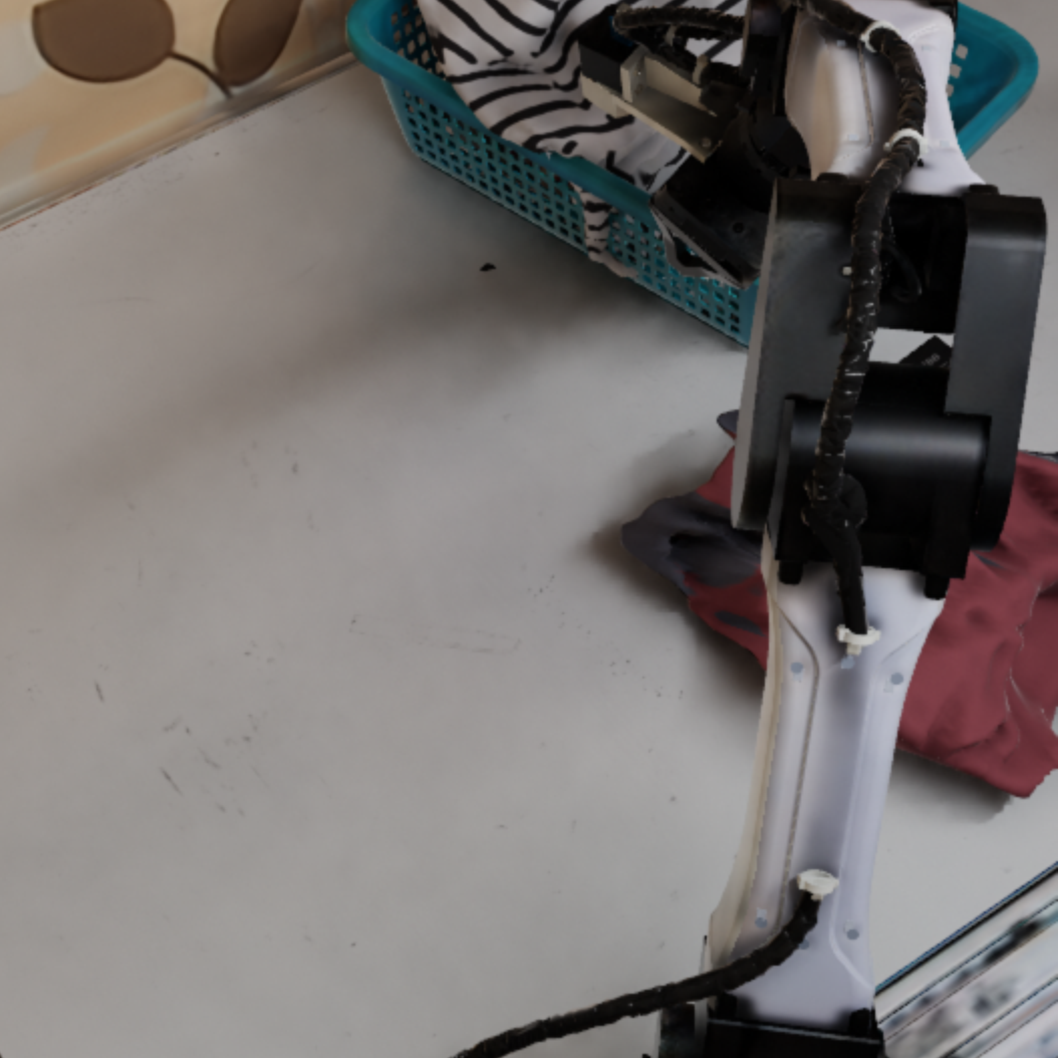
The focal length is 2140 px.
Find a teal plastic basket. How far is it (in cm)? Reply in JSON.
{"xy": [364, 33], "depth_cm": 128.7}
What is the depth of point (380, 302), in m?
1.304
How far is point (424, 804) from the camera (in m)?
1.090
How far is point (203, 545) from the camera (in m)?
1.196
